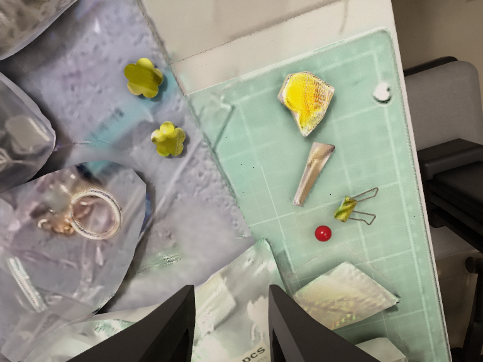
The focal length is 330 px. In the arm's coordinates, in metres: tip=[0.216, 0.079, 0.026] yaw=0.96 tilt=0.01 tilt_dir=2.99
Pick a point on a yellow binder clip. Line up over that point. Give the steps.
Yellow binder clip: at (345, 210)
Spot straight below the gripper: (237, 198)
Gap right in the picture ≈ 0.068 m
Gap up in the picture ≈ -0.006 m
Picture right, in the arm's axes = (cos(yaw), sin(yaw)) = (cos(0.96), sin(0.96)) = (0.574, 0.819)
Picture up, in the arm's axes = (-sin(yaw), cos(yaw)) = (-0.819, 0.574)
Move = gap right * picture right + gap up * picture up = 0.068 * (0.574, 0.819) + (-0.006) * (-0.819, 0.574) = (0.044, 0.052) m
New position = tip + move = (0.216, 0.079) + (0.044, 0.052) = (0.260, 0.131) m
Distance to move = sqrt(0.044^2 + 0.052^2) = 0.068 m
Lined up before the move (within 0.02 m)? 0.068 >= 0.02, so no
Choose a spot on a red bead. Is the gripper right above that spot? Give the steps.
Red bead: at (322, 235)
Spot straight below the gripper: (237, 198)
Gap right in the picture ≈ 0.054 m
Gap up in the picture ≈ -0.021 m
Picture right, in the arm's axes = (cos(yaw), sin(yaw)) = (cos(0.96), sin(0.96)) = (0.574, 0.819)
Picture up, in the arm's axes = (-sin(yaw), cos(yaw)) = (-0.819, 0.574)
Move = gap right * picture right + gap up * picture up = 0.054 * (0.574, 0.819) + (-0.021) * (-0.819, 0.574) = (0.048, 0.032) m
New position = tip + move = (0.216, 0.079) + (0.048, 0.032) = (0.264, 0.111) m
Distance to move = sqrt(0.048^2 + 0.032^2) = 0.058 m
Lined up (within 0.02 m)? 0.058 >= 0.02, so no
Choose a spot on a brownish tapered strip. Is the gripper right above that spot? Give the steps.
Brownish tapered strip: at (318, 155)
Spot straight below the gripper: (237, 198)
Gap right in the picture ≈ 0.049 m
Gap up in the picture ≈ 0.029 m
Picture right, in the arm's axes = (cos(yaw), sin(yaw)) = (cos(0.96), sin(0.96)) = (0.574, 0.819)
Picture up, in the arm's axes = (-sin(yaw), cos(yaw)) = (-0.819, 0.574)
Move = gap right * picture right + gap up * picture up = 0.049 * (0.574, 0.819) + 0.029 * (-0.819, 0.574) = (0.004, 0.057) m
New position = tip + move = (0.216, 0.079) + (0.004, 0.057) = (0.220, 0.136) m
Distance to move = sqrt(0.004^2 + 0.057^2) = 0.057 m
Lined up (within 0.02 m)? 0.057 >= 0.02, so no
